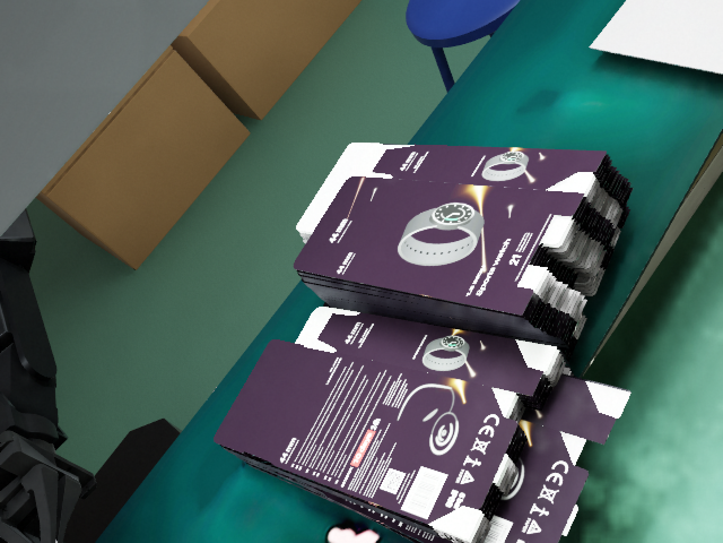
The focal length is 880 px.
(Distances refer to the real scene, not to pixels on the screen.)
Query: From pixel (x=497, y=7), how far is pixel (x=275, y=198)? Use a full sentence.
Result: As the crow flies, pixel (x=497, y=7) to pixel (x=275, y=198) is 105.6 centimetres.
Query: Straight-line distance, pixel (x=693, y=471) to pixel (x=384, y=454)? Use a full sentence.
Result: distance from pixel (x=693, y=471) to pixel (x=384, y=454) is roughly 20.5 centimetres
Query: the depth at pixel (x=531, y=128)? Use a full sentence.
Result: Measured from the camera, pixel (x=531, y=128) is 80.2 centimetres away.
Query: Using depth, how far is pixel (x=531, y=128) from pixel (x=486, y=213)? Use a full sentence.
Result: The direct distance between pixel (x=531, y=128) and pixel (x=486, y=213) works out to 19.7 centimetres.
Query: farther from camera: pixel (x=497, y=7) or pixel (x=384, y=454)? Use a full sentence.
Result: Of pixel (x=497, y=7) and pixel (x=384, y=454), the one with the larger depth is pixel (x=497, y=7).
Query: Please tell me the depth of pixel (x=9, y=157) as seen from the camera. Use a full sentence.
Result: The camera sees pixel (x=9, y=157) at a depth of 32.8 centimetres.
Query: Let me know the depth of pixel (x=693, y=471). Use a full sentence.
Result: In this image, the depth of pixel (x=693, y=471) is roughly 58.1 centimetres.
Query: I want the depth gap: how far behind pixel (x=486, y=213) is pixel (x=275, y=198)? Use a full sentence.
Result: Along the optical axis, pixel (x=275, y=198) is offset behind pixel (x=486, y=213) by 178.5 centimetres.
